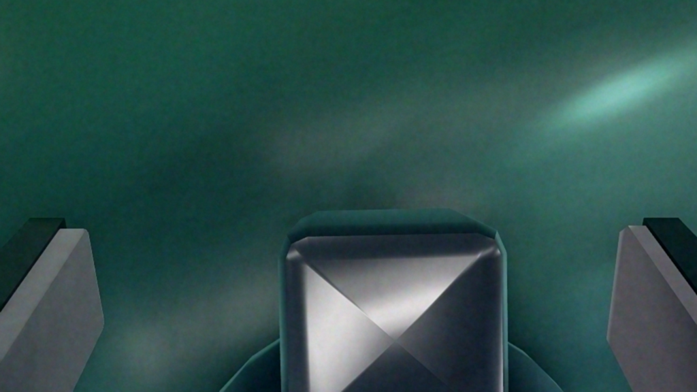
From the fingertips, the distance to the point at (382, 261) comes to 10 millimeters.
In the gripper frame, the vertical correction needed to align with the point at (229, 39) is 12 millimeters up.
The left-right offset of the point at (493, 132) with respect to the end effector is 27 millimeters right.
